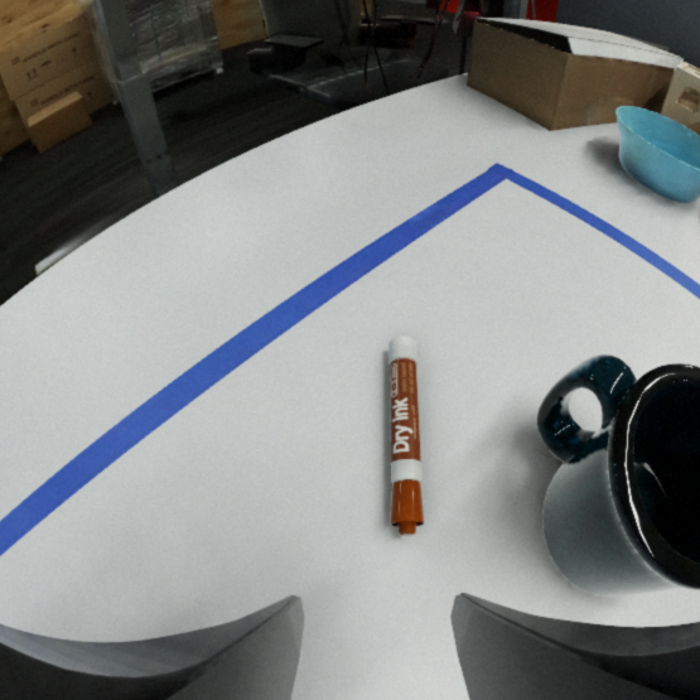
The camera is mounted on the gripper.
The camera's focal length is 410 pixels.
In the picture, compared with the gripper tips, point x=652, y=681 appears lower.
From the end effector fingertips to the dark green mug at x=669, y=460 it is 199 millimeters.
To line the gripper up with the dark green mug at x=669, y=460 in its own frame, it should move 176 millimeters right and 26 millimeters down.
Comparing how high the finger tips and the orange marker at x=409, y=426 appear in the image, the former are lower.
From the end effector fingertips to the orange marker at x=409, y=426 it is 131 millimeters.
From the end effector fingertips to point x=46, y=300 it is 396 millimeters.
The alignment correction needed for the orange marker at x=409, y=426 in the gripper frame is 21 millimeters right and 12 millimeters down.
